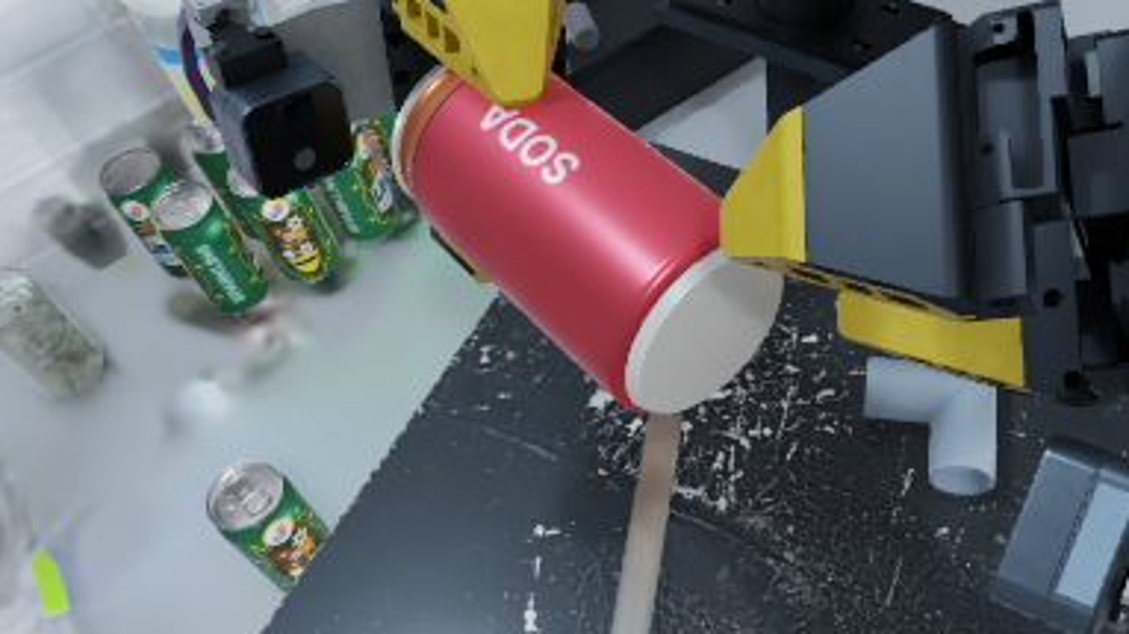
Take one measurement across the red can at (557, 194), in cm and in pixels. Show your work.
Real size: about 14.3 cm
Endpoints: (430, 73), (740, 368)
Size in pixels = sqrt((740 - 430)^2 + (368 - 73)^2) = 428 px
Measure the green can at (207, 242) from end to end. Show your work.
Real size: about 12.7 cm
Endpoints: (165, 186), (255, 306)
Size in pixels = sqrt((255 - 165)^2 + (306 - 186)^2) = 150 px
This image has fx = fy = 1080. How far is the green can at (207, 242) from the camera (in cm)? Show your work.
Depth = focal length * real size / size in pixels = 1080 * 12.7 / 150 = 91.4 cm
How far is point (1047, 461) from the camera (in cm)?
24.4
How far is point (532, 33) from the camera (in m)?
0.339
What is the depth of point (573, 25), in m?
1.005
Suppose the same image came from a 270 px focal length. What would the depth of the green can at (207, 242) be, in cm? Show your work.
Depth = focal length * real size / size in pixels = 270 * 12.7 / 150 = 22.9 cm
